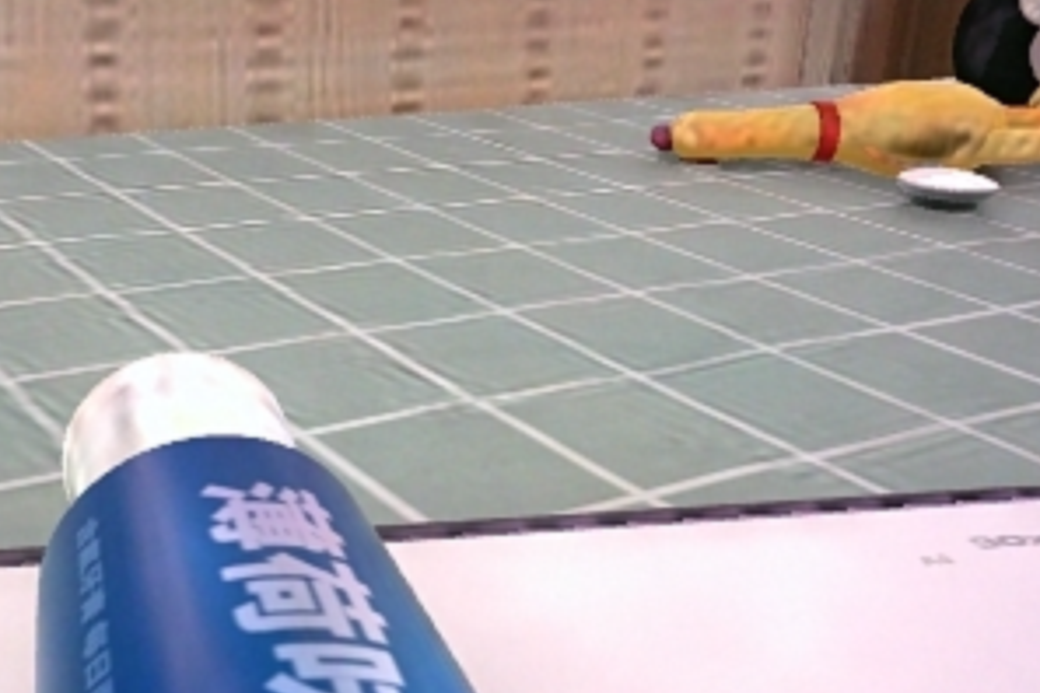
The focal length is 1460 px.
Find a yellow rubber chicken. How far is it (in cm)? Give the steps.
Position in the image: (863, 134)
Endpoints: (874, 87), (881, 174)
Size in pixels = sqrt((881 - 874)^2 + (174 - 87)^2) = 87 px
Real size ≈ 2.8 cm
Distance from the camera = focal length * real size / size in pixels = 1460 * 2.8 / 87 = 47.0 cm
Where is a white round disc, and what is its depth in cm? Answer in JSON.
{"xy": [964, 190], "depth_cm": 43.3}
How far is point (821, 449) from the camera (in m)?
0.258
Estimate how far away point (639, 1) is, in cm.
63.6
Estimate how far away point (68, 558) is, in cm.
13.5
